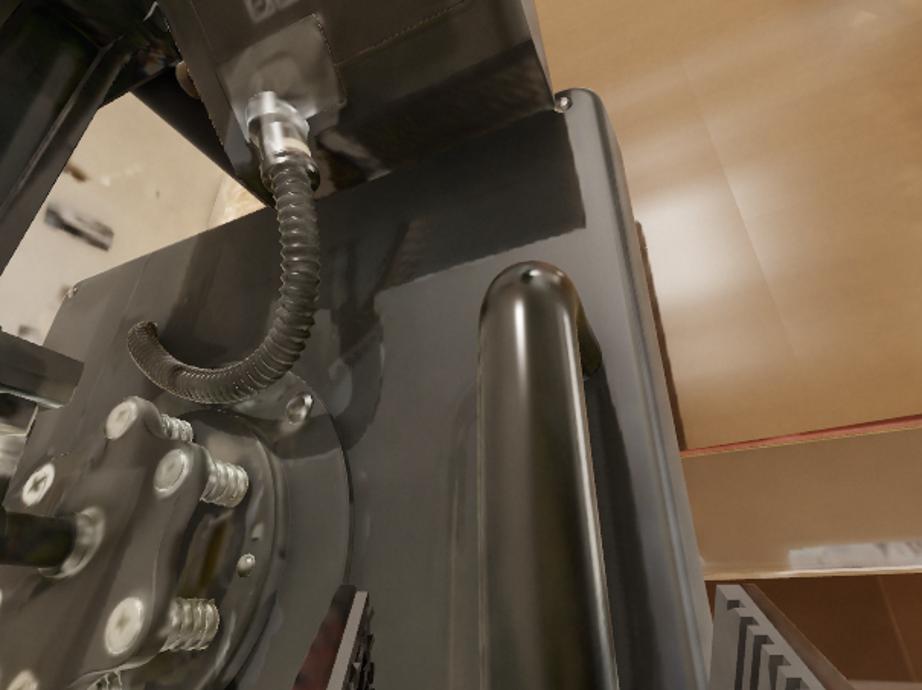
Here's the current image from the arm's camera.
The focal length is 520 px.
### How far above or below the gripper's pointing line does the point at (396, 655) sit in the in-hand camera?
down 5.3 cm

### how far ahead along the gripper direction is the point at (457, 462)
around 8.8 cm

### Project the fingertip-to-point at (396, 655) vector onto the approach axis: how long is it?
around 6.0 cm

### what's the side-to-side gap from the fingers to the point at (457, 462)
left 1.6 cm

